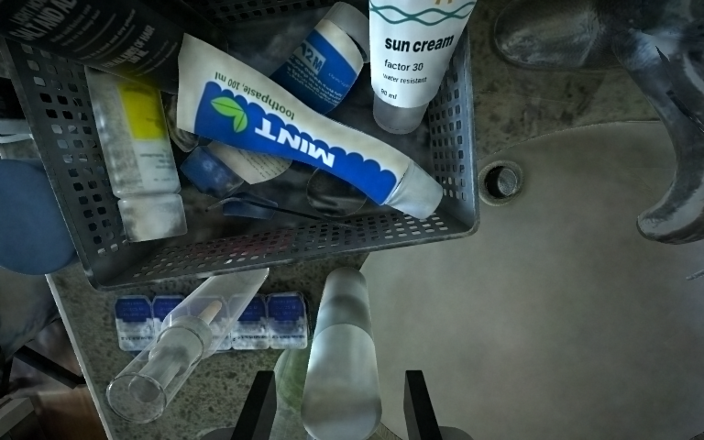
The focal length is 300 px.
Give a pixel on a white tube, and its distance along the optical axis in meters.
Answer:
(407, 60), 0.145 meters

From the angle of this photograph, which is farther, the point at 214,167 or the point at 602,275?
the point at 602,275

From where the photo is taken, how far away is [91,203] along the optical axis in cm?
17.5

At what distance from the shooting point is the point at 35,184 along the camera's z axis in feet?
0.554

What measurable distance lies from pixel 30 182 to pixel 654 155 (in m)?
0.513

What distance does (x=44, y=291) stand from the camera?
66.6 centimetres

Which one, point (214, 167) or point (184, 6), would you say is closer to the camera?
point (184, 6)

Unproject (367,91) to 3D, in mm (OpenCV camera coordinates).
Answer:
(10, -89, 205)

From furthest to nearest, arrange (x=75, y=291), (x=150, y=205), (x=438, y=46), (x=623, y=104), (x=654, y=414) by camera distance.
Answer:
(x=654, y=414), (x=75, y=291), (x=623, y=104), (x=150, y=205), (x=438, y=46)

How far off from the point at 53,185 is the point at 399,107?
192mm

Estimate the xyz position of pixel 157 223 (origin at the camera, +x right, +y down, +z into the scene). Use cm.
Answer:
(-11.7, 0.2, 17.9)

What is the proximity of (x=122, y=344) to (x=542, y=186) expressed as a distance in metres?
0.461

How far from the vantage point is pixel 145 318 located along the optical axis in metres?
0.227

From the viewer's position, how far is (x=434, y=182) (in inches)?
6.96

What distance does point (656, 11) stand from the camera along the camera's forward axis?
0.151 m

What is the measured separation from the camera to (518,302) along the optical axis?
0.391 m

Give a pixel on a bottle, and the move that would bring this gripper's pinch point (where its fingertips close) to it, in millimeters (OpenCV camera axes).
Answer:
(115, 104), offset (-129, -141, 30)

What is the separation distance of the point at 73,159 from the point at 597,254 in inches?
20.13

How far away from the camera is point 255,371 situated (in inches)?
10.12
